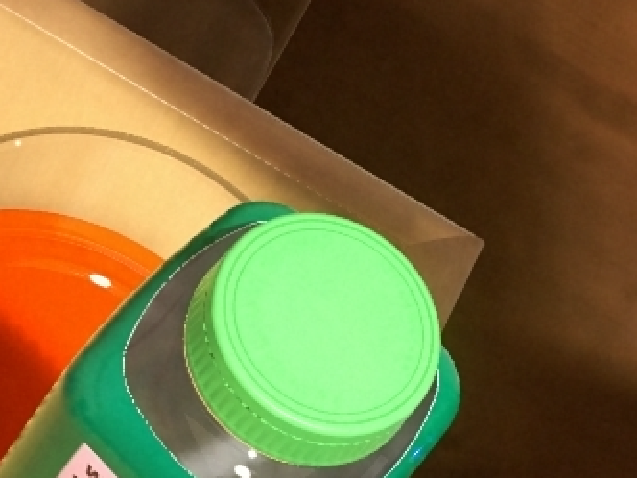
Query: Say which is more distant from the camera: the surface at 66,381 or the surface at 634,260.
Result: It would be the surface at 634,260.
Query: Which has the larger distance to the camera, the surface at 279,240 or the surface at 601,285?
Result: The surface at 601,285, it's more distant.
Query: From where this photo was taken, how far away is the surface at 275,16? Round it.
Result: 1.92 m or so.
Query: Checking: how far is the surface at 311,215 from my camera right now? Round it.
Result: It's 1.05 m away.
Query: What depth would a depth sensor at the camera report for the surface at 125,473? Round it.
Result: The depth is 1.05 m.
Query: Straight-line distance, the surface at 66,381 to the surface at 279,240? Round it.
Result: It comes to 0.06 m.
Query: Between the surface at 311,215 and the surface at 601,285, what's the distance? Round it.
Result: I get 1.40 m.
